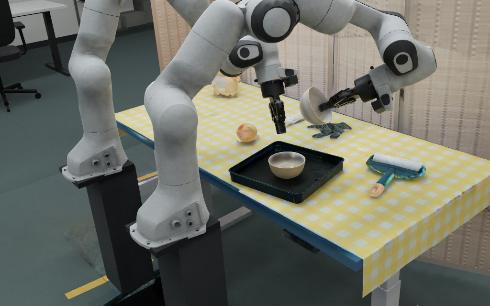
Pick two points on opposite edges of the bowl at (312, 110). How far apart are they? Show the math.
Real size ≈ 10.9 cm
Opposite edges: (307, 89), (321, 124)
Apparent size = sqrt((321 - 307)^2 + (124 - 89)^2) = 38 px
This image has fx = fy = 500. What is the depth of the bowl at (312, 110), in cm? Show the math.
Distance from the camera = focal length * real size / apparent size = 500 * 10.9 / 38 = 143.4 cm
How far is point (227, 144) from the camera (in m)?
1.867
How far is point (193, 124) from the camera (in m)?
1.171
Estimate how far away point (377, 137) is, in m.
1.843
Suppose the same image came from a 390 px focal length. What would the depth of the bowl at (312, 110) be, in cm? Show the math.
Distance from the camera = focal length * real size / apparent size = 390 * 10.9 / 38 = 111.9 cm
